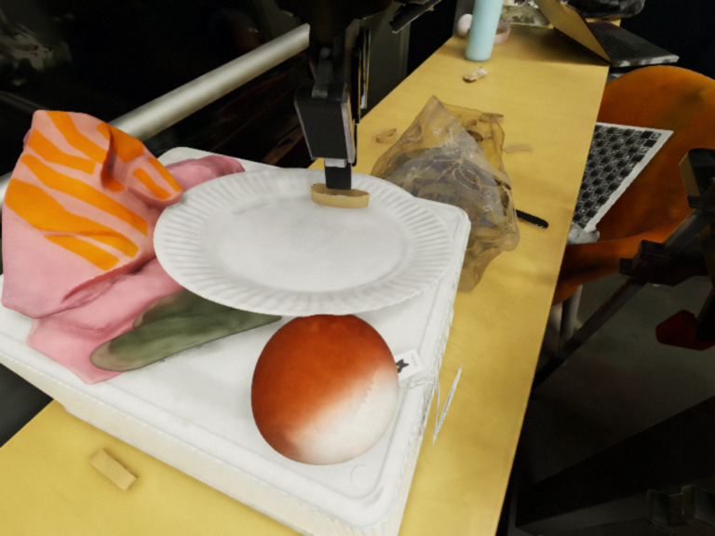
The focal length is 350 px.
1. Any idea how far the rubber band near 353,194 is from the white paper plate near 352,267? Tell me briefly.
Estimated: 11.0 cm.
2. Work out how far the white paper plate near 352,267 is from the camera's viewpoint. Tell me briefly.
25.7 cm.
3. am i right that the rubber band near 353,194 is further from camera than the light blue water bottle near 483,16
No
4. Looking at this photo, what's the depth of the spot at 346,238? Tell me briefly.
The spot at 346,238 sits about 29.0 cm away.
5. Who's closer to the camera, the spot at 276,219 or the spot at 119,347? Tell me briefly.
It's the spot at 119,347.
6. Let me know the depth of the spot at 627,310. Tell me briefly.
Close to 129.9 cm.
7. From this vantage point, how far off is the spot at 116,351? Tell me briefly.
Around 22.6 cm.
